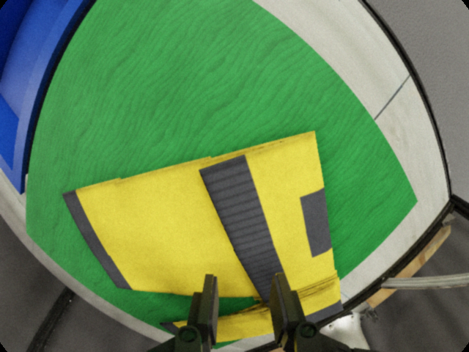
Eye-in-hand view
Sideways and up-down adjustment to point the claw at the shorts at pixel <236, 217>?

left 0.2 inches; up 1.5 inches

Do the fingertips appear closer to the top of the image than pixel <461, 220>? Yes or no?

no

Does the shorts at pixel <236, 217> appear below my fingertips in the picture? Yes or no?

no

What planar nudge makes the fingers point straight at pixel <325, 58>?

right 3.6 inches; up 7.1 inches

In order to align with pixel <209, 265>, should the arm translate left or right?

left

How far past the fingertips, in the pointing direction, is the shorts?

1.3 inches

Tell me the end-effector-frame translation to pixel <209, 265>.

left 1.1 inches; down 0.7 inches; forward 1.7 inches

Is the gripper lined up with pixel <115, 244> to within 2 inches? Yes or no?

no

